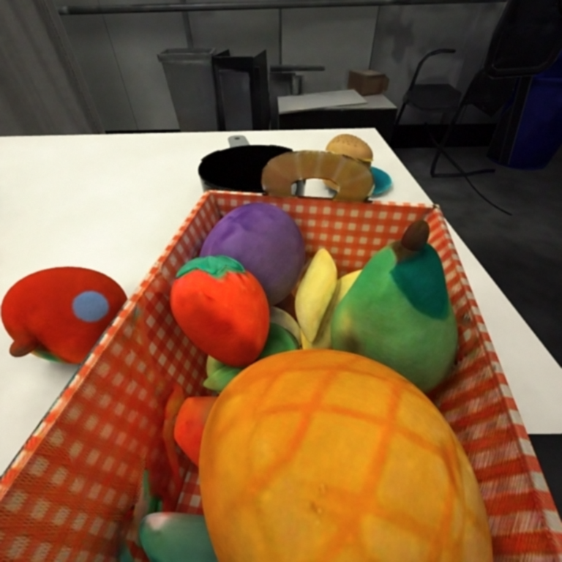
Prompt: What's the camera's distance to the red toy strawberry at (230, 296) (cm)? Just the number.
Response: 15.4

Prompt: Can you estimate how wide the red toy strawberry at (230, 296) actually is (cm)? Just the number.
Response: 6.1

